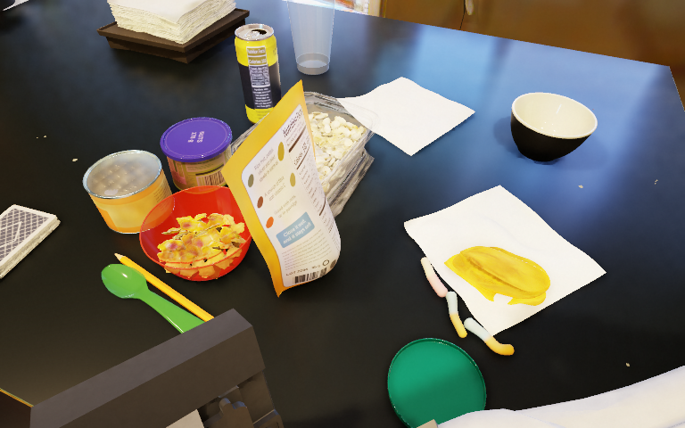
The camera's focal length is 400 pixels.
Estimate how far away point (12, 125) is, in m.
0.63
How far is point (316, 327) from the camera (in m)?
0.41
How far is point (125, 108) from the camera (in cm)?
67.2
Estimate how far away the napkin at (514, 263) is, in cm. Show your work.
Actual span ≈ 16.5 cm
Opposite edges: (463, 199), (548, 305)
Span in pixels = √((548 − 463)² + (305 − 199)²) = 136 px
Depth = focal length × actual span ÷ span in pixels = 400 × 16.5 ÷ 136 = 48.5 cm
